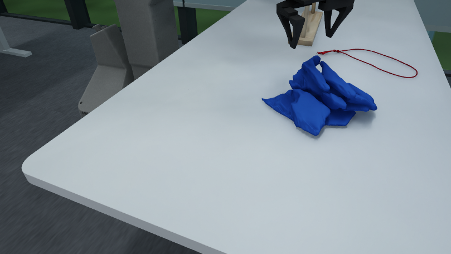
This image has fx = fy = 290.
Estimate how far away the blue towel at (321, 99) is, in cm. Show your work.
True size ≈ 13.5 cm
Opposite edges: (300, 128), (339, 77)
Size in the image = √((339 - 300)² + (128 - 77)²) = 64 px
Distance = focal length · true size / size in the image = 290 · 13.5 / 64 = 61.2 cm
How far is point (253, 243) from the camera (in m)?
0.388
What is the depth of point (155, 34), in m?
1.160
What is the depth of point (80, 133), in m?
0.589
